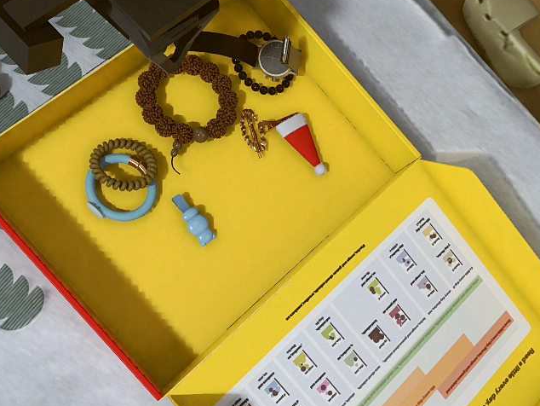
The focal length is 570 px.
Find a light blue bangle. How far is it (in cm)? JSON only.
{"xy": [149, 203], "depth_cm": 54.3}
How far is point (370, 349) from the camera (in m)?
0.534
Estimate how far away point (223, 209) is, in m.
0.569
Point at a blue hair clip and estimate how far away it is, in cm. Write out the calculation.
Location: (196, 221)
Opposite edges: (174, 196), (211, 241)
Size in pixels = sqrt((211 - 174)^2 + (241 - 196)^2) = 58 px
Real size: about 5.5 cm
Depth = focal length * real size / size in pixels = 570 * 5.5 / 58 = 54.1 cm
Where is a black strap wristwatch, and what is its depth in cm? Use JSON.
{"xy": [272, 52], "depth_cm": 59.3}
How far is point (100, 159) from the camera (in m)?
0.534
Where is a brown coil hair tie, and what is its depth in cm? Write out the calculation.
Location: (149, 177)
Opposite edges: (90, 156), (157, 173)
Size in pixels = sqrt((157 - 90)^2 + (173 - 156)^2) = 69 px
Real size: about 6.3 cm
Depth = focal length * real size / size in pixels = 570 * 6.3 / 69 = 52.0 cm
